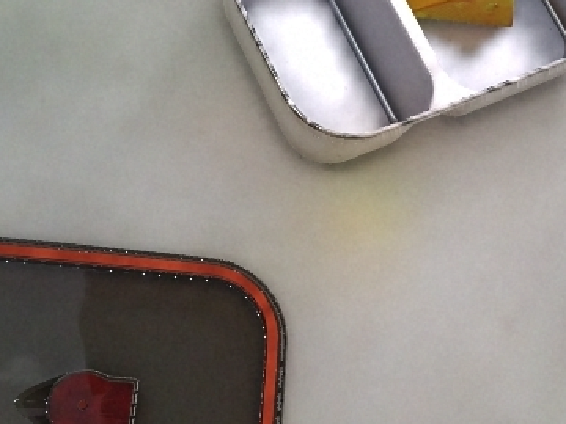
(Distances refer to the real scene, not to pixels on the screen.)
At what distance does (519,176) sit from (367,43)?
11.7 centimetres

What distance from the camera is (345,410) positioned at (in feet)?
1.487

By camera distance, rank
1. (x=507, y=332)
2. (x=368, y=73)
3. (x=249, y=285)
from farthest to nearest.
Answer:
1. (x=368, y=73)
2. (x=507, y=332)
3. (x=249, y=285)

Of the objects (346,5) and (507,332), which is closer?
(507,332)

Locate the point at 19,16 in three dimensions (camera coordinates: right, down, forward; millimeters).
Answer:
(-144, -107, 497)

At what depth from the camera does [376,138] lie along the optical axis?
1.502 ft

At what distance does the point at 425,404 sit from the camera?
459 millimetres

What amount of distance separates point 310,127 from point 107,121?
118 millimetres

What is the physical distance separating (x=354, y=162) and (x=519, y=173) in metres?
0.098

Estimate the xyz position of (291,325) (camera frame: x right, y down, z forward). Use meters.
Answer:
(0.005, 0.059, 0.463)

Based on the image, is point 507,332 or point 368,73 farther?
point 368,73

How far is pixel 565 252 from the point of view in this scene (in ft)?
1.629

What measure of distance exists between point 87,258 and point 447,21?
253 mm

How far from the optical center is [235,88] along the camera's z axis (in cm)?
50.0

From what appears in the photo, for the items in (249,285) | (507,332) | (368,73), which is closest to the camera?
(249,285)

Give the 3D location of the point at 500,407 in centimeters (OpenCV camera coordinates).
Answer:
(11.5, 10.3, 46.4)

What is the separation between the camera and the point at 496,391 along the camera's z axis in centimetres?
46.6

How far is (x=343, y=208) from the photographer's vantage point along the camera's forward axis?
48.7 cm

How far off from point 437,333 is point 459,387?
0.030m

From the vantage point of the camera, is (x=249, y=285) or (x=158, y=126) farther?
(x=158, y=126)

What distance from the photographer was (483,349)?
0.473 m

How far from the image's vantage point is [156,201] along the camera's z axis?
474mm

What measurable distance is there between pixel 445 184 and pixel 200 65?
6.05 inches
